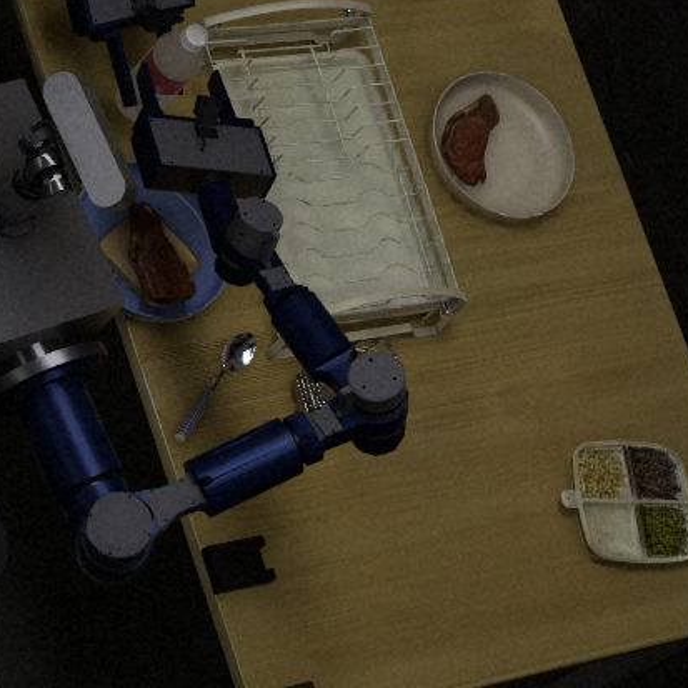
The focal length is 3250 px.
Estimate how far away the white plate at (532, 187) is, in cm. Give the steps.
Real size ≈ 21.1 cm
Edge pixels: (444, 91), (557, 204)
Size in pixels = √((557 - 444)² + (204 - 91)²) = 160 px
Depth = focal length · real size / size in pixels = 3250 · 21.1 / 160 = 428.6 cm
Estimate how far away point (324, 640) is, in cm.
391.5
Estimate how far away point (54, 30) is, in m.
4.088
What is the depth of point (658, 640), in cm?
412.6
